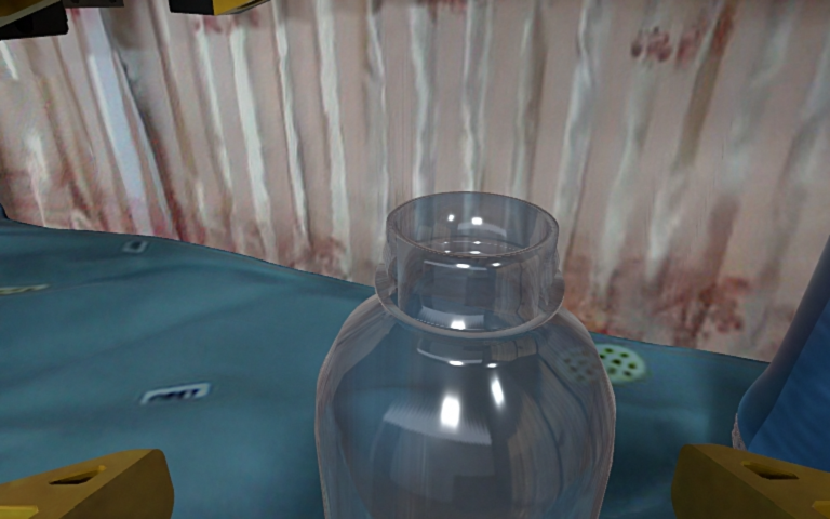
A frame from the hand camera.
Before grasping the point at column 808, row 453, should you move the gripper right?
Answer: Yes.
Current distance from fingertips to the point at column 802, row 310?
Answer: Roughly 0.133m.
Quick one: lateral offset from the jaws to the point at column 806, row 369?
Answer: 0.110m right.
Robot self-check: advance 0.04m in gripper direction; still short of the point at column 806, row 369?
Answer: Yes.
tcp to the point at column 808, row 453 along the approach axis, how far
Answer: Roughly 0.042m.
